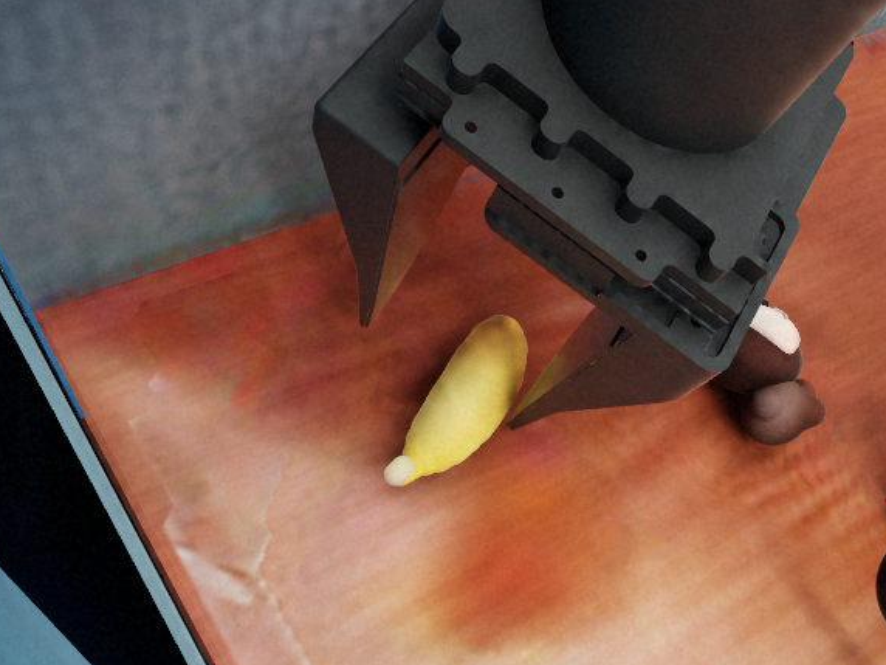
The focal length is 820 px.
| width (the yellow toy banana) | 2 cm |
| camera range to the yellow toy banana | 23 cm |
